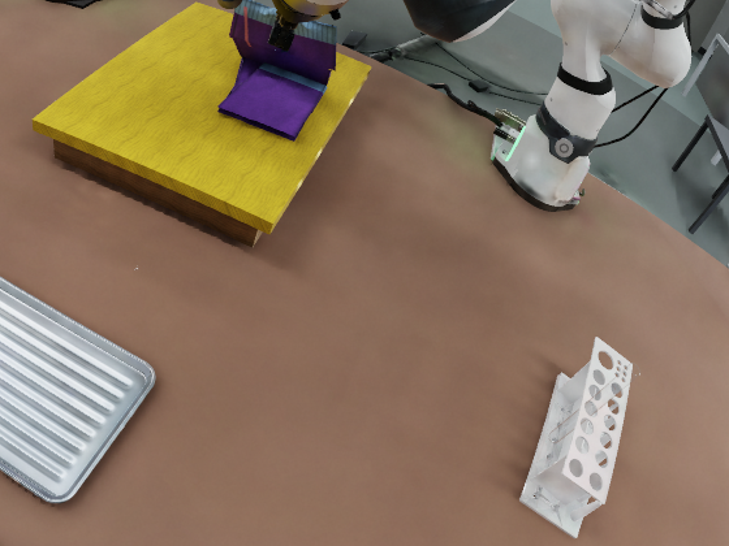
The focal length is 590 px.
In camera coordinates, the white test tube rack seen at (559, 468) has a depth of 64.0 cm.
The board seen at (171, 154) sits 71.0 cm from the camera.
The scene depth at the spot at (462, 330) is 79.5 cm.
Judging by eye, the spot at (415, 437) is 66.2 cm from the camera.
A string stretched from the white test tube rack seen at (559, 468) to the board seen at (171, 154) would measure 61.1 cm.
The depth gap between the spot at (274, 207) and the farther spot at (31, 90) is 11.5 cm.
